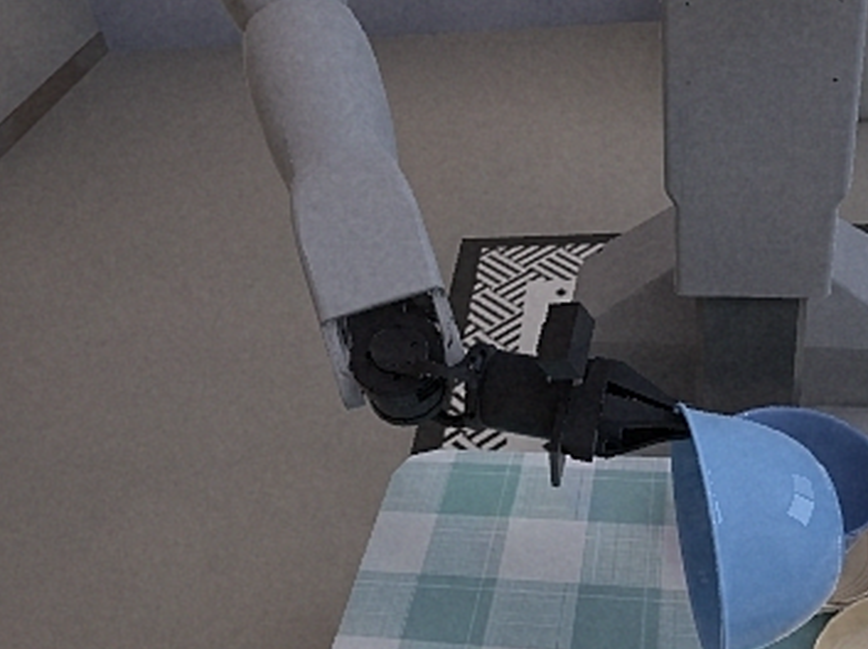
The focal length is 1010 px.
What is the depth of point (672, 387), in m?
1.39
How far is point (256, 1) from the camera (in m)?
0.81
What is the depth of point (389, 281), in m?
0.71
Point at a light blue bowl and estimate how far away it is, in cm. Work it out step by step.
Pixel: (751, 512)
Edges: (741, 417), (779, 641)
Span in the image = sqrt((779 - 741)**2 + (641 - 417)**2) = 227 px
Real span ~ 13.5 cm
Depth = focal length * real span / span in the image = 1010 * 13.5 / 227 = 60.1 cm
